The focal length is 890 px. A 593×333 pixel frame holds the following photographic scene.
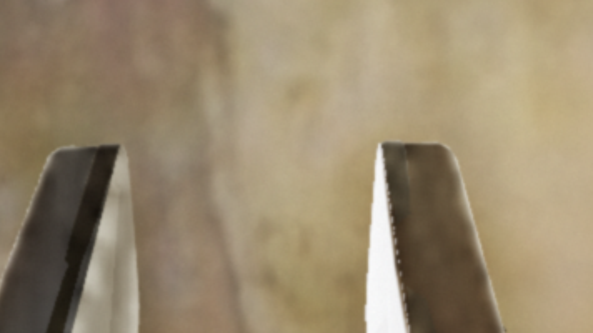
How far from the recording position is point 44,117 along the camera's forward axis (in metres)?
0.128

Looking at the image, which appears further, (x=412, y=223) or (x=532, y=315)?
(x=532, y=315)

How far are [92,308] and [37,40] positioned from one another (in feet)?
0.256

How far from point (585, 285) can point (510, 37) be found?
36 mm

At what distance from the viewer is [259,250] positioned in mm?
125

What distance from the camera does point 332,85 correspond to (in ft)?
0.415

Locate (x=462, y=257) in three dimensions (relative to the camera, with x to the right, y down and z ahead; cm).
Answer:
(1.1, 0.6, 6.1)

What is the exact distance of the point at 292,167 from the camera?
126 mm

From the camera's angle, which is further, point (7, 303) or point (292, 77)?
point (292, 77)

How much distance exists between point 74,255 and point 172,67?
70mm

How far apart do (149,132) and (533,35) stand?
0.056m

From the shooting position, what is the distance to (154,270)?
126mm

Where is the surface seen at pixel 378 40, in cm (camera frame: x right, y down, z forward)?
(1.2, -1.8, 12.7)

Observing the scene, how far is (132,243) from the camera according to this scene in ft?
0.262

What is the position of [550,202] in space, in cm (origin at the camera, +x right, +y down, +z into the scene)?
(3.5, 0.5, 12.4)

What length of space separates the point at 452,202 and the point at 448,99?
61 mm

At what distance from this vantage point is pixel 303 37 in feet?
0.418

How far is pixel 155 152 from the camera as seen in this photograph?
0.127m

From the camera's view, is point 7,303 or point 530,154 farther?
point 530,154

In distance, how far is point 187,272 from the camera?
0.125 metres

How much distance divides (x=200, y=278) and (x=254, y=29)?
0.037 metres
